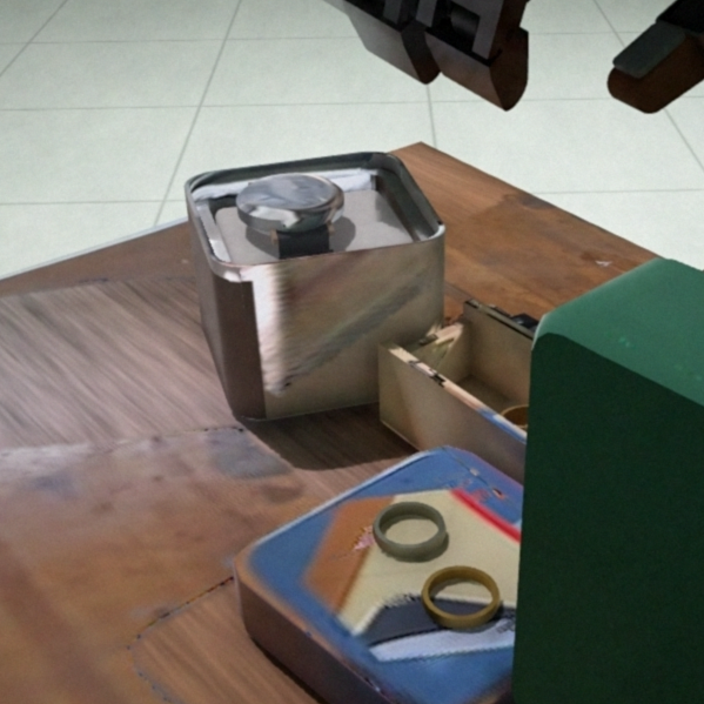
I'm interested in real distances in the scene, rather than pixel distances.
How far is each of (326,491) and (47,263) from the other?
0.740ft

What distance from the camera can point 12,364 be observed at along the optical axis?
1.501 ft

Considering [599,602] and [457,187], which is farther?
[457,187]

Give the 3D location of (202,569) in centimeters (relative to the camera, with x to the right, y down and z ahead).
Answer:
(-4.7, 6.9, 34.8)

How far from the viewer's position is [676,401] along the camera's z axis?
0.166 meters

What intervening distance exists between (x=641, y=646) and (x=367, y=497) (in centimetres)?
15.3

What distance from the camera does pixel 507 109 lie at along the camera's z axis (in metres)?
0.407

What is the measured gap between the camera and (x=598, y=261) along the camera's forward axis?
517 millimetres

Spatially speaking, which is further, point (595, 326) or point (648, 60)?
point (648, 60)

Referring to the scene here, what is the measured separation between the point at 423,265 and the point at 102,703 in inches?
7.22

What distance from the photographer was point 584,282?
0.500m

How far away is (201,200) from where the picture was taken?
44.6cm

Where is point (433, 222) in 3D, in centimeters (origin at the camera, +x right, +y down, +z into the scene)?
(3.0, -4.8, 41.0)

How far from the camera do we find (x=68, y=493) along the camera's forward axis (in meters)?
0.384

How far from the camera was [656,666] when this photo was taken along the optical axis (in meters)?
0.193

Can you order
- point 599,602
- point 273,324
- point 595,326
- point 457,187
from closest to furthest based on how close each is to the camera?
point 595,326 → point 599,602 → point 273,324 → point 457,187

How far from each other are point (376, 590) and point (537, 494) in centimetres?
11.4
